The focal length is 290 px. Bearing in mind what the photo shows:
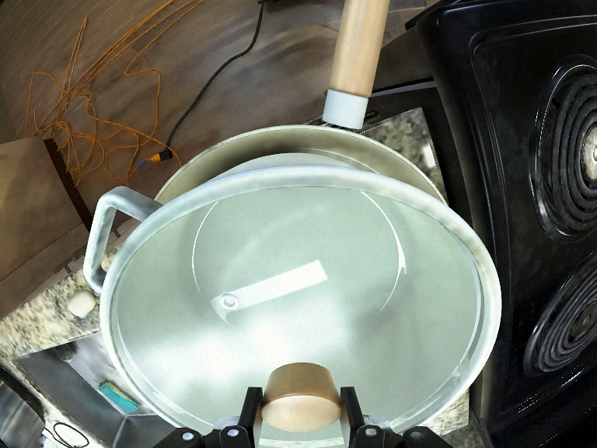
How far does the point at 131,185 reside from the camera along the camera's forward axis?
109.6 cm

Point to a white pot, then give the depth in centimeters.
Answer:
(107,204), 13.6 centimeters

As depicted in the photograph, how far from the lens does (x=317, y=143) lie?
0.22m

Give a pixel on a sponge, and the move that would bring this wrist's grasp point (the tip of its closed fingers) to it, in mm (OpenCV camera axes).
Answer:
(130, 405), offset (-452, 387, 433)

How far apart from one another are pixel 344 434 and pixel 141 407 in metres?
0.79

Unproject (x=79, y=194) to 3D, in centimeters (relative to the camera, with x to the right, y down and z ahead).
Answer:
(-104.5, -14.3, 110.2)

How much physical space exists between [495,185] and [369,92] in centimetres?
11.2

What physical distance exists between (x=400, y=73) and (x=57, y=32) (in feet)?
5.06

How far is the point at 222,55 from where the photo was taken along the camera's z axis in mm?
917

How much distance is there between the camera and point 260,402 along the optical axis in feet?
0.42

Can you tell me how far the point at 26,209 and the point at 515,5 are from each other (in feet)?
4.42

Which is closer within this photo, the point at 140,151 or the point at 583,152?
the point at 583,152

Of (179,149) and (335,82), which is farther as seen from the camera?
(179,149)

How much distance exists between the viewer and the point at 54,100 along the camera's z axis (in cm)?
92.9

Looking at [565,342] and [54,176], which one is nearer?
[565,342]

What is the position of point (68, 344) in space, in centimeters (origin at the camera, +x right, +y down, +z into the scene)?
(-56.7, 29.6, 51.2)

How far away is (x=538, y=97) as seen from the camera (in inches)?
6.12

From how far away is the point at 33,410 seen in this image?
40.4 cm

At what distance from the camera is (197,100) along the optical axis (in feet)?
3.18
